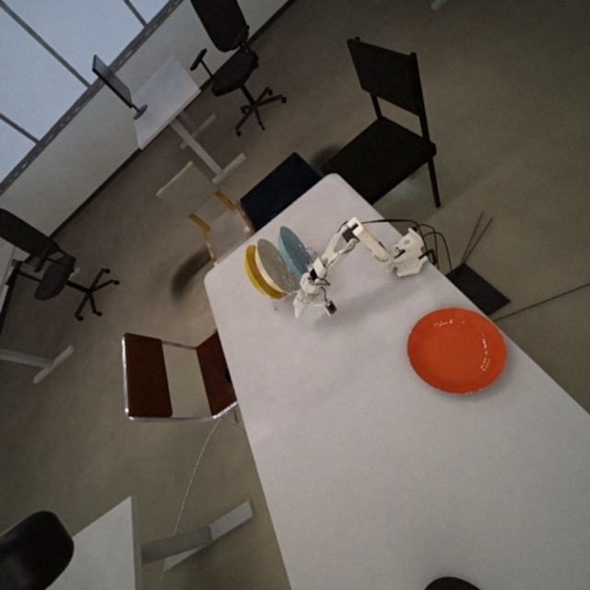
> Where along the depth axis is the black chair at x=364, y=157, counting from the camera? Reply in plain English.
About 152.9 cm.
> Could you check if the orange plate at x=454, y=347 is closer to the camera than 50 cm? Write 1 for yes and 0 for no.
0
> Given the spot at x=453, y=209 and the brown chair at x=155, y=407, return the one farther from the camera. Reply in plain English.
The spot at x=453, y=209 is the more distant one.
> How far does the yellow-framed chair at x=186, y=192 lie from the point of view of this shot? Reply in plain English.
It's about 169.9 cm away.
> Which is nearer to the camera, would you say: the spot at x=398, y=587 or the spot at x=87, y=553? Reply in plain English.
The spot at x=398, y=587 is nearer.
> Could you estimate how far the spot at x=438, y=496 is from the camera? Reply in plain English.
It's roughly 60.4 cm from the lens.
